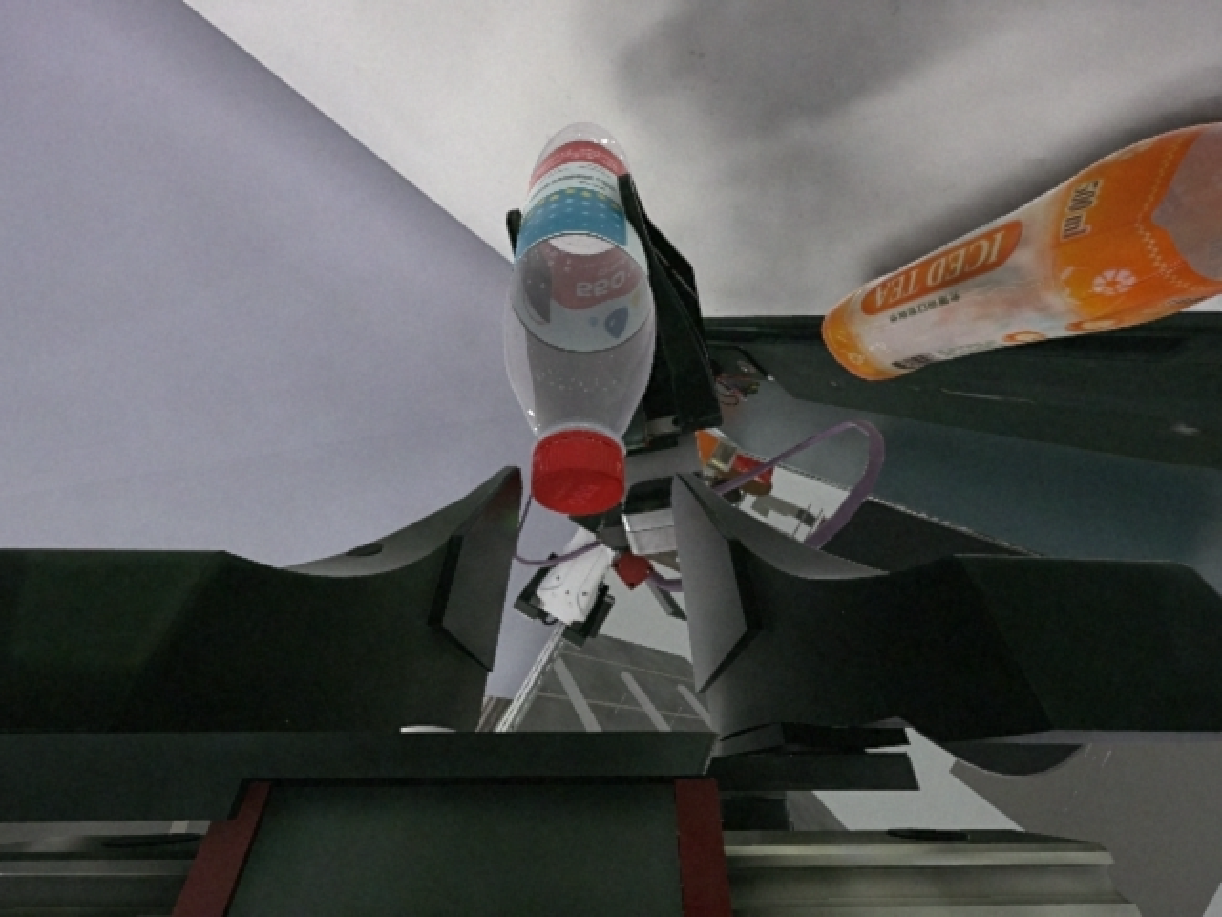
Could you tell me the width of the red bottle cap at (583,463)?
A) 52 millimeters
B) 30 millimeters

B

